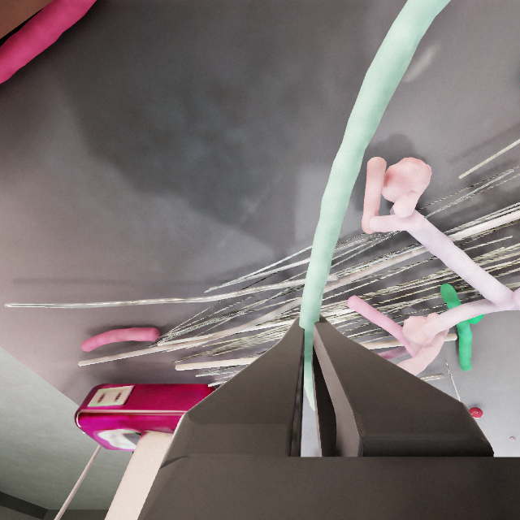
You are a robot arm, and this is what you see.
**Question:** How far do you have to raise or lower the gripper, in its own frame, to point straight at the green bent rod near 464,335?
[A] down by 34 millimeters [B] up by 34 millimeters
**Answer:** [A]

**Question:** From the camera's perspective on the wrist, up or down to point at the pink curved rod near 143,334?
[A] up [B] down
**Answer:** [B]

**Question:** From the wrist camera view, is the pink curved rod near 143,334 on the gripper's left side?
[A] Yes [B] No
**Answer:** [A]

